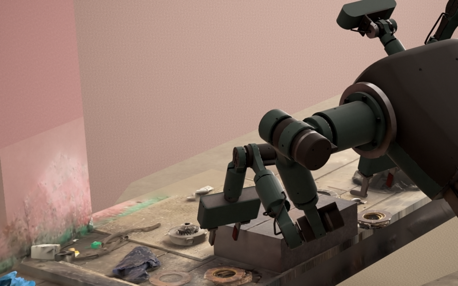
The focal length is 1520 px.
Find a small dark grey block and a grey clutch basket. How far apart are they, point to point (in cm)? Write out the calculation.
Small dark grey block: at (66, 257), depth ≈ 398.4 cm
Grey clutch basket: at (185, 234), depth ≈ 408.1 cm
Offset in the image plane ≈ 31.3 cm
Depth offset = 408.1 − 398.4 = 9.7 cm
Total distance = √(offset in the image plane² + depth offset²) = √(31.3² + 9.7²) = 32.8 cm
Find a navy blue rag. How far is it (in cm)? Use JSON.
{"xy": [134, 270], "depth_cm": 387.4}
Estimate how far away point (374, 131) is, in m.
3.237
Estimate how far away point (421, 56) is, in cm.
333.2
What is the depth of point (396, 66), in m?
3.290
